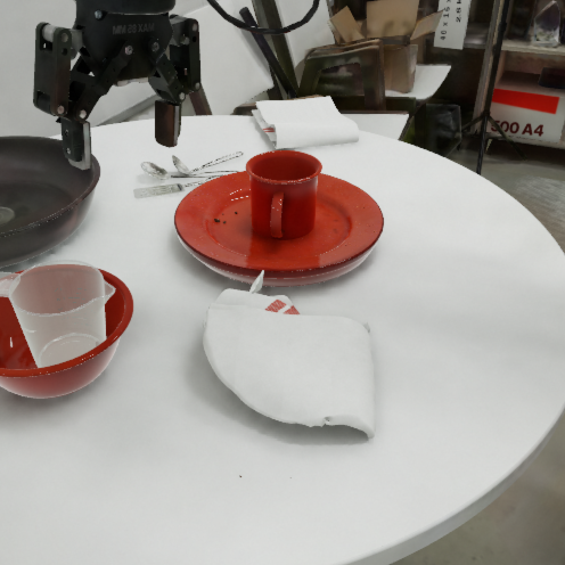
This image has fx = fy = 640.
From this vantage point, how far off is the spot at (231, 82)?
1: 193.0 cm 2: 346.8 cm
1
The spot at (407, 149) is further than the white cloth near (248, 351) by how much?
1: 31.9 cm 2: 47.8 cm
2
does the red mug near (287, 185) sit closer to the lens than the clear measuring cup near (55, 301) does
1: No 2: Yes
1
